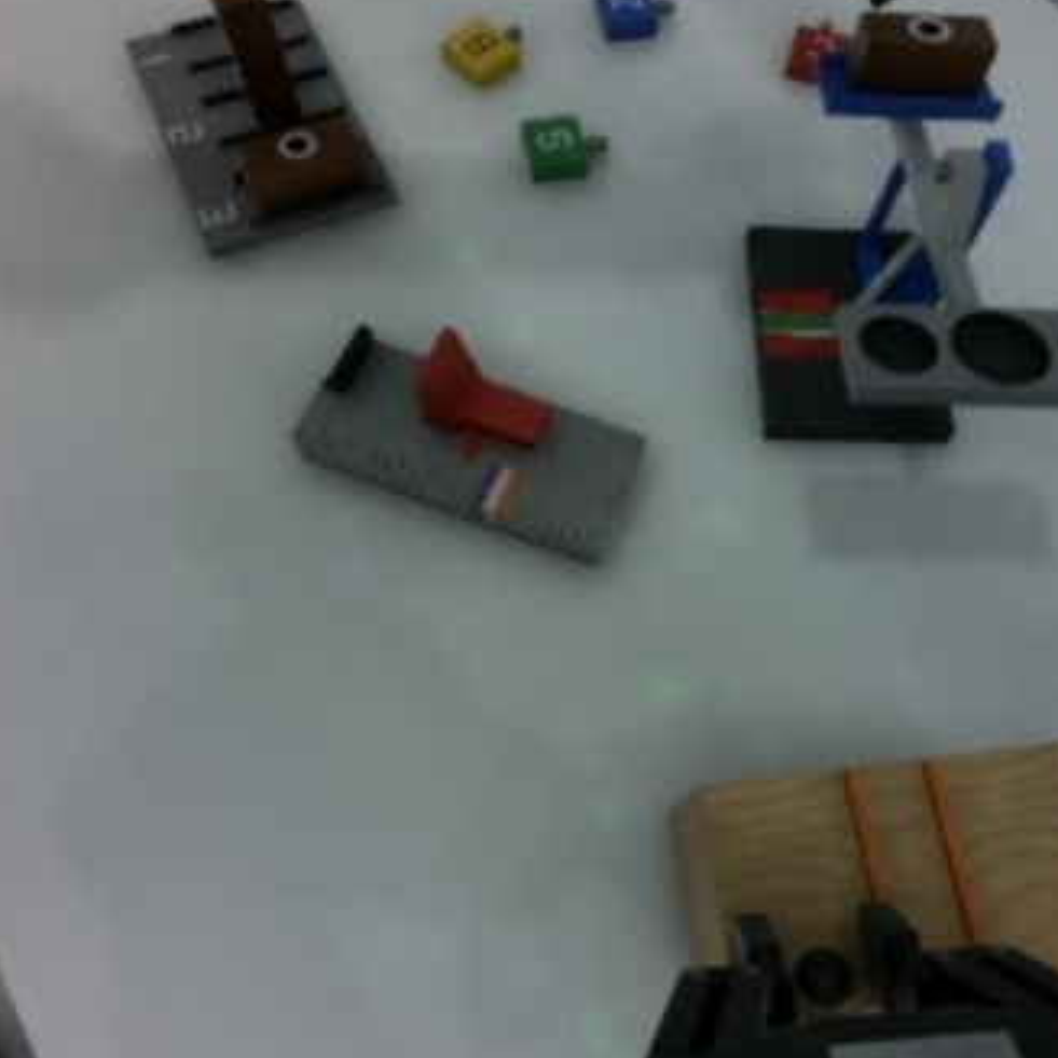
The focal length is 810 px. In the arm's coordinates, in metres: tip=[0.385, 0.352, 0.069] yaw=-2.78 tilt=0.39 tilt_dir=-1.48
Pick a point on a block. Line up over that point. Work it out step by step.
Block: at (936, 59)
Spot straight below the gripper: (800, 944)
Error right in the image ~ 0.088 m
Error up in the image ~ 0.272 m
Image right, in the arm's axes = (cos(yaw), sin(yaw)) = (cos(-2.78), sin(-2.78)) = (-0.935, -0.354)
Image up, in the arm's axes = (-sin(yaw), cos(yaw)) = (0.354, -0.935)
Move = error right * image right + error up * image up = 0.088 * (-0.935, -0.354) + 0.272 * (0.354, -0.935) = (0.014, -0.285) m
New position = tip + move = (0.385, 0.352) + (0.014, -0.285) = (0.399, 0.067) m
Length of the move = sqrt(0.014**2 + (-0.285)**2) = 0.285 m
Lined up to begin with (within 0.02 m)? 0.285 >= 0.02, so no
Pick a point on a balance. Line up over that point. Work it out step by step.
Balance: at (826, 351)
Spot straight below the gripper: (800, 944)
Error right in the image ~ 0.059 m
Error up in the image ~ 0.204 m
Image right, in the arm's axes = (cos(yaw), sin(yaw)) = (cos(-2.78), sin(-2.78)) = (-0.935, -0.354)
Image up, in the arm's axes = (-sin(yaw), cos(yaw)) = (0.354, -0.935)
Move = error right * image right + error up * image up = 0.059 * (-0.935, -0.354) + 0.204 * (0.354, -0.935) = (0.017, -0.212) m
New position = tip + move = (0.385, 0.352) + (0.017, -0.212) = (0.402, 0.140) m
Length of the move = sqrt(0.017**2 + (-0.212)**2) = 0.213 m
Lined up to begin with (within 0.02 m)? 0.213 >= 0.02, so no
